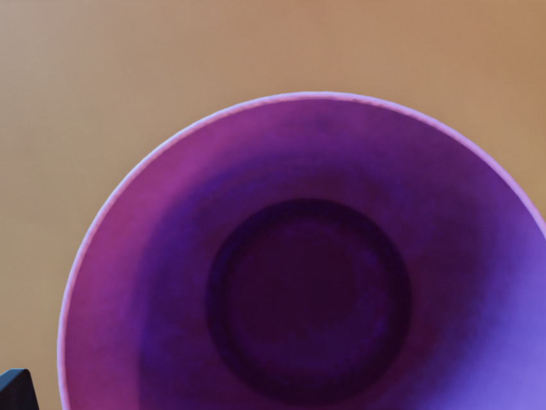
Which is more close to camera, the surface at <537, 352> or the surface at <239, 23>? Format: JSON
Answer:
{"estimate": "surface at <537, 352>"}
Distance of the surface at <537, 352> relative to the surface at <2, 15>? In cm, please. Format: JSON
Answer:
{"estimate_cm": 16.5}
distance camera the surface at <489, 382>
In cm, please. Format: JSON
Answer:
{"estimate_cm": 12.8}
